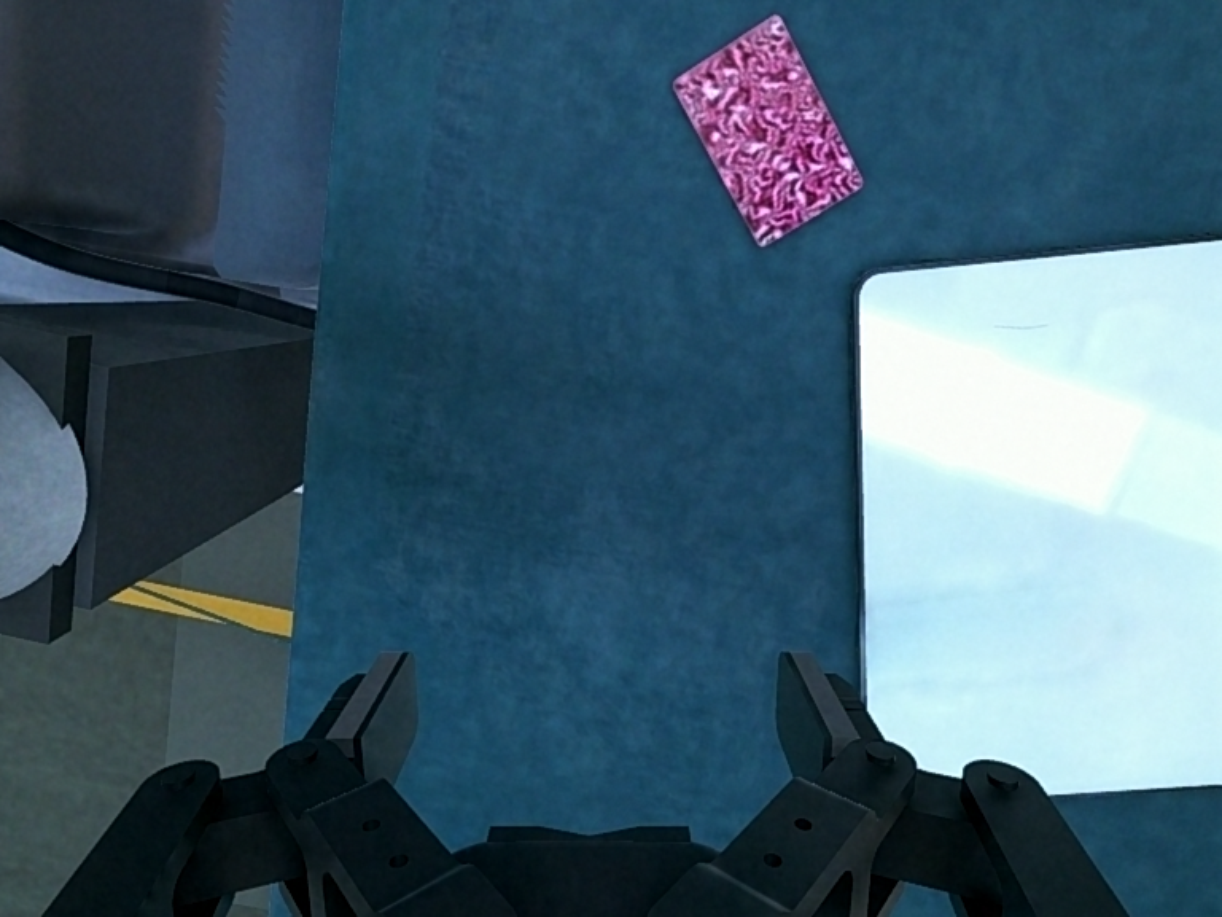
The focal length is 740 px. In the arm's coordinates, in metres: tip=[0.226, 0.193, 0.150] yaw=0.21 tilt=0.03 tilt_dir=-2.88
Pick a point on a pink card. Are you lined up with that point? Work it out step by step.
Pink card: at (739, 96)
Where the gripper would land: (614, 469)
Gap right in the picture ≈ 0.059 m
Gap up in the picture ≈ 0.181 m
Picture right, in the arm's axes = (cos(yaw), sin(yaw)) = (cos(0.21), sin(0.21)) = (0.978, 0.208)
Picture up, in the arm's axes = (-sin(yaw), cos(yaw)) = (-0.208, 0.978)
Move = gap right × picture right + gap up × picture up = 0.059 × (0.978, 0.208) + 0.181 × (-0.208, 0.978) = (0.020, 0.189) m
Target = tip + move = (0.226, 0.193) + (0.020, 0.189) = (0.246, 0.382) m
Distance to move = √(0.020² + 0.189²) = 0.190 m
Lined up (within 0.02 m)? 0.190 ≥ 0.02, so no
